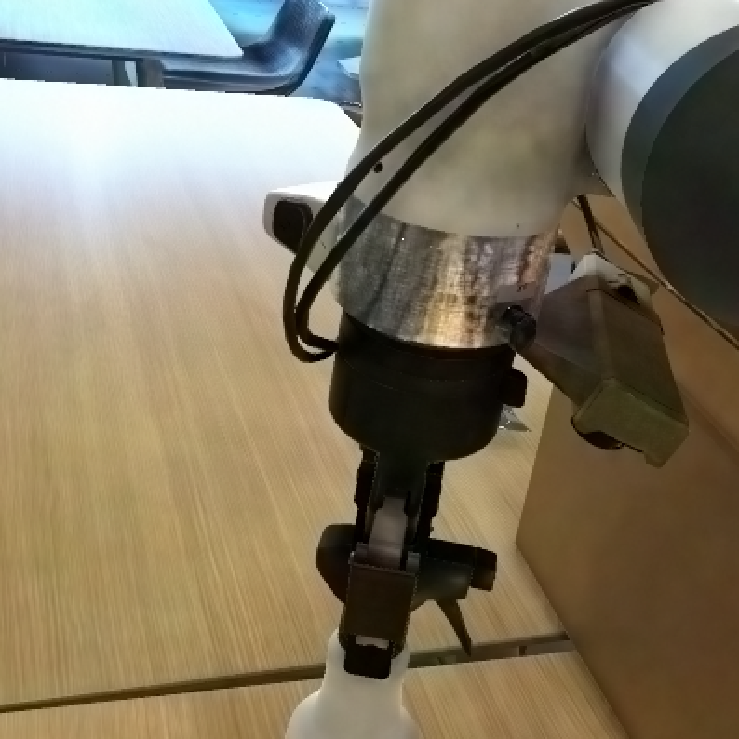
<question>If you measured from the camera, would point 611,607 or point 107,497 be closer?</question>
<answer>Point 611,607</answer>
<question>Pick the farther one: point 71,689 or point 490,475.</question>
<answer>Point 490,475</answer>
<question>Compare the depth of point 168,358 and point 427,417; which is closer to the camera?</question>
<answer>Point 427,417</answer>
<question>Need depth of point 525,412 from the camera.</question>
<answer>Approximately 119.6 centimeters</answer>
